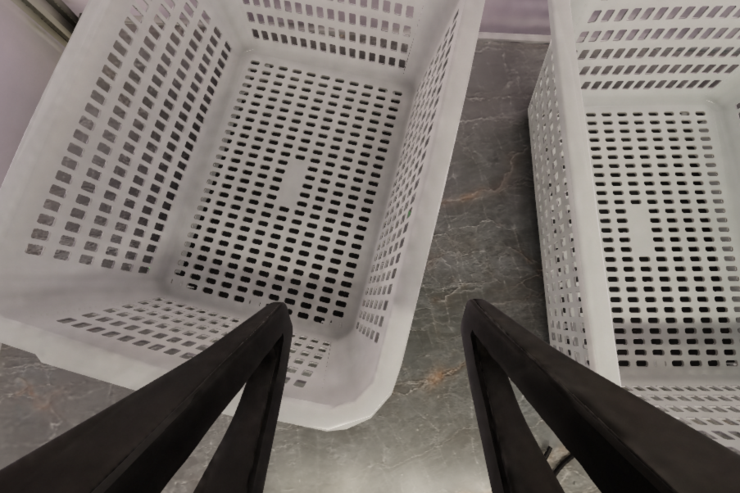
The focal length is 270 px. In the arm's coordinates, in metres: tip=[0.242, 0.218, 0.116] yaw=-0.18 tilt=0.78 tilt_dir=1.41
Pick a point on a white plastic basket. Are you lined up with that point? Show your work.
White plastic basket: pixel (15, 295)
Going straight down, the gripper lands at: (374, 315)
Error right in the image ≈ -0.227 m
Error up in the image ≈ 0.013 m
Image right, in the arm's axes = (cos(yaw), sin(yaw)) = (cos(-0.18), sin(-0.18)) = (0.984, -0.179)
Image up, in the arm's axes = (-sin(yaw), cos(yaw)) = (0.179, 0.984)
Move = error right · image right + error up · image up = -0.227 · (0.984, -0.179) + 0.013 · (0.179, 0.984) = (-0.221, 0.053) m
Goal = tip + move = (0.242, 0.218) + (-0.221, 0.053) = (0.021, 0.271) m
Distance to move = √((-0.221)² + 0.053²) = 0.227 m
Lined up (within 0.02 m)? 0.227 ≥ 0.02, so no
